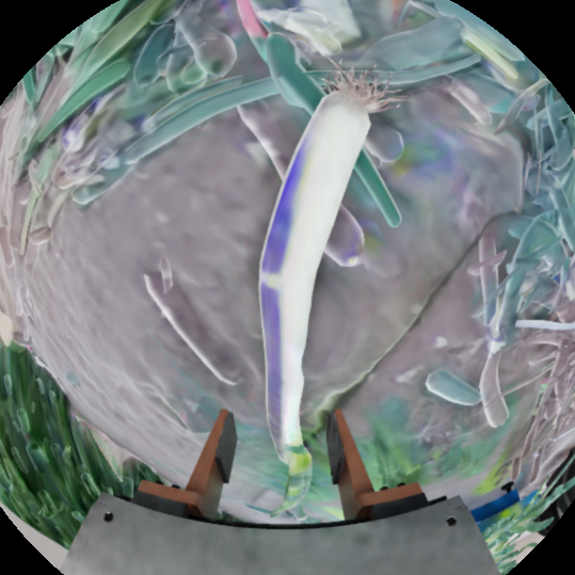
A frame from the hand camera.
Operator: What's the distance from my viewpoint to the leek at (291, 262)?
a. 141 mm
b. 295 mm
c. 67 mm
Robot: a
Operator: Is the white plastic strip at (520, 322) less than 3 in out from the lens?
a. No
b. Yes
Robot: a
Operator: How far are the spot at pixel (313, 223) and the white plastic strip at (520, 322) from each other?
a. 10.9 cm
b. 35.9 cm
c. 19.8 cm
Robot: c
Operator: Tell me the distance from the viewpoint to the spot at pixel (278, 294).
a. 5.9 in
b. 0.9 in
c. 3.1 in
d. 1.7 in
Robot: a
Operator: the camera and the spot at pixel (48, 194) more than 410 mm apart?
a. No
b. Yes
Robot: a
